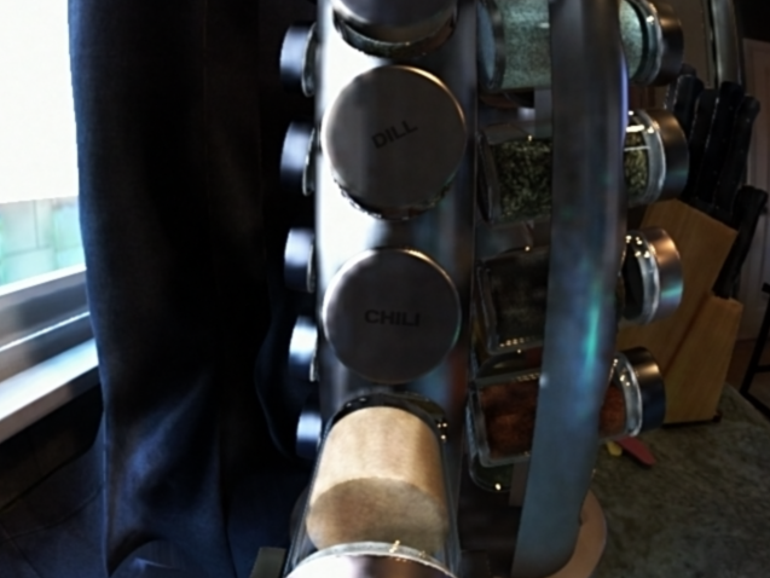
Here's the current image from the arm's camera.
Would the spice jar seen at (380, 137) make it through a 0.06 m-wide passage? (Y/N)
Y.

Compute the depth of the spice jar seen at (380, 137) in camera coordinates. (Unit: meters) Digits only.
0.140

